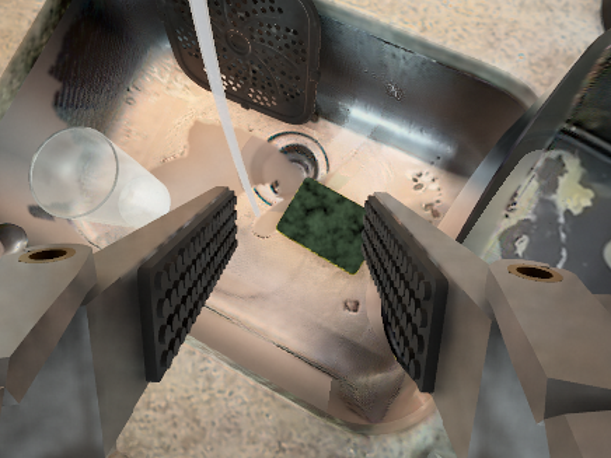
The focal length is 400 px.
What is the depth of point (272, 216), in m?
0.473
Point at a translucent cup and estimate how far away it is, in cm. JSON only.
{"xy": [76, 191], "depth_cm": 41.4}
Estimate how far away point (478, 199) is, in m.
0.178
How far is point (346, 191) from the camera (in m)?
0.468
